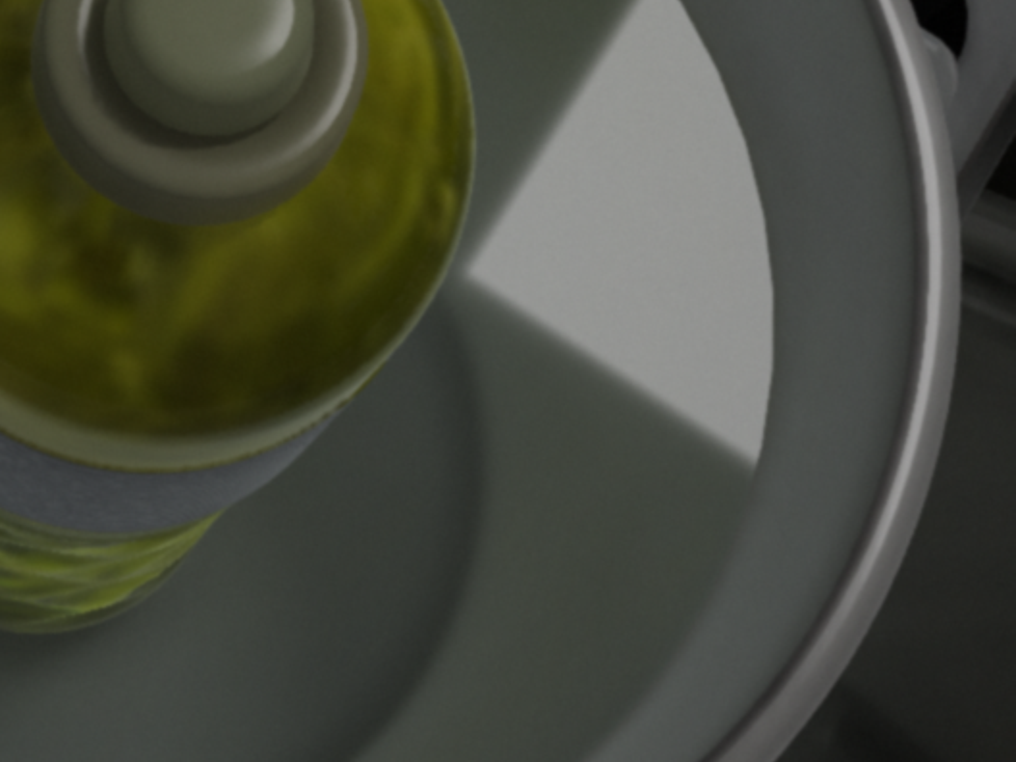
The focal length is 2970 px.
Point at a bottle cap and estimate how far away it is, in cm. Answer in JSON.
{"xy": [228, 4], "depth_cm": 24.5}
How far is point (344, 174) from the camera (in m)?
0.27
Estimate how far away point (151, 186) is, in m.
0.25
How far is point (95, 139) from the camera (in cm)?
24.9
